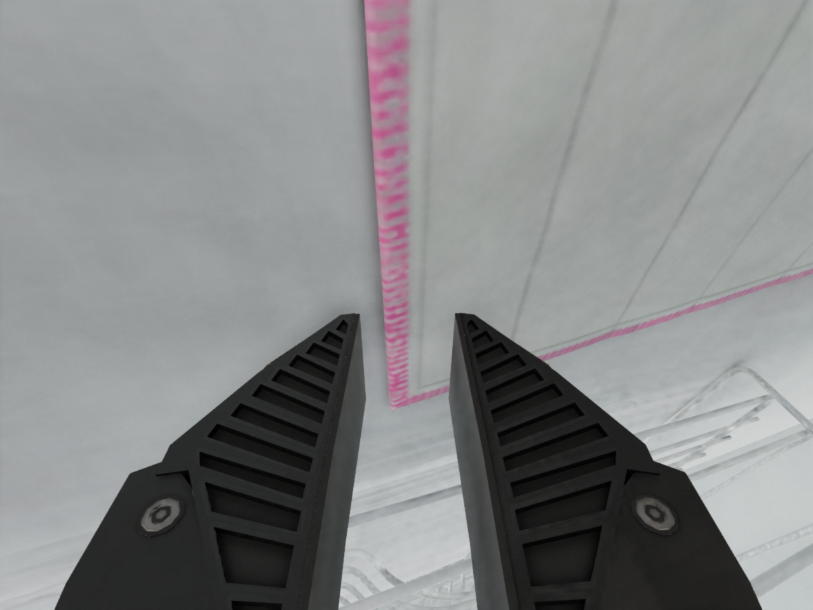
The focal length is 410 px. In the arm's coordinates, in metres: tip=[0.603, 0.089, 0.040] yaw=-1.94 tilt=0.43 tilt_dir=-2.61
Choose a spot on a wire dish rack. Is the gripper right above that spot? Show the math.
Wire dish rack: pixel (671, 424)
Going straight down, the gripper lands at: (386, 314)
Gap right in the image ≈ 0.157 m
Gap up in the image ≈ -0.130 m
Image right, in the arm's axes = (cos(yaw), sin(yaw)) = (cos(-1.94), sin(-1.94)) = (-0.361, -0.933)
Image up, in the arm's axes = (-sin(yaw), cos(yaw)) = (0.933, -0.361)
Move = gap right × image right + gap up × image up = 0.157 × (-0.361, -0.933) + (-0.130) × (0.933, -0.361) = (-0.178, -0.100) m
Target = tip + move = (0.603, 0.089) + (-0.178, -0.100) = (0.425, -0.011) m
Length of the move = √((-0.178)² + (-0.100)²) = 0.204 m
Lined up (within 0.02 m)? 0.204 ≥ 0.02, so no
